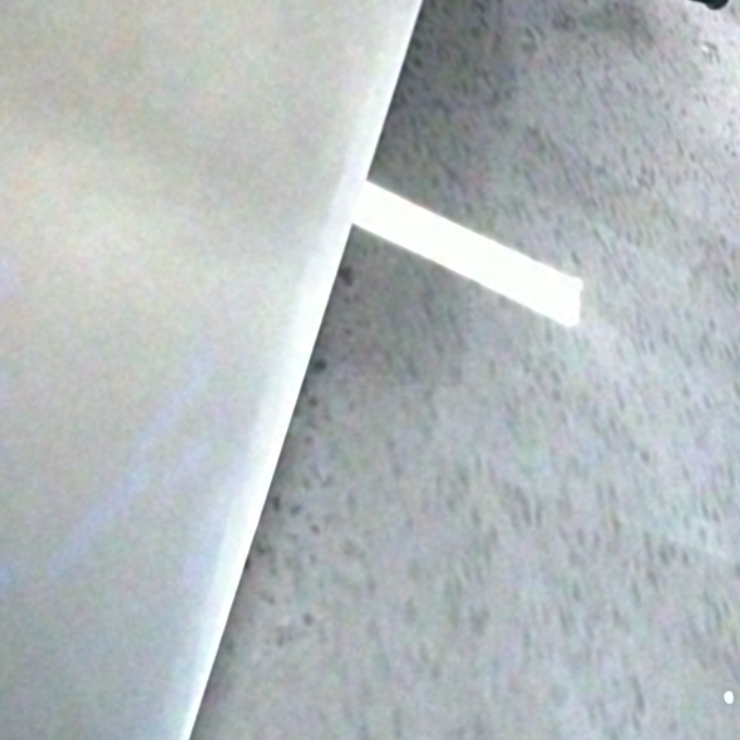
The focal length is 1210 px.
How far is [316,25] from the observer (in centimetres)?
22.5

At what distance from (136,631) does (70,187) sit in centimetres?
7.0

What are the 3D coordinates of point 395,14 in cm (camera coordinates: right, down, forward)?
(0.5, -7.0, 23.7)

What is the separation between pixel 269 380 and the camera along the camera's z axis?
0.208 m

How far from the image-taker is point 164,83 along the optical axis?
0.678ft

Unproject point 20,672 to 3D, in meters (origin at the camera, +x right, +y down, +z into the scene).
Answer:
(-0.050, 0.044, 0.178)

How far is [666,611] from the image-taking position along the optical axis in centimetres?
28.0

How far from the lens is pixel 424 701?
237 millimetres

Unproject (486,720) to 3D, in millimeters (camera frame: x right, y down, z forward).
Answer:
(24, 71, 244)

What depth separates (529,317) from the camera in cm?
27.8

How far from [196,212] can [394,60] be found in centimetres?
5.6

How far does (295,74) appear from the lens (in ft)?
0.725

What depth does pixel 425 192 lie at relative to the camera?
26.8 cm

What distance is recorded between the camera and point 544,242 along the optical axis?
28.6cm

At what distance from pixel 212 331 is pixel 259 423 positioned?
0.057ft
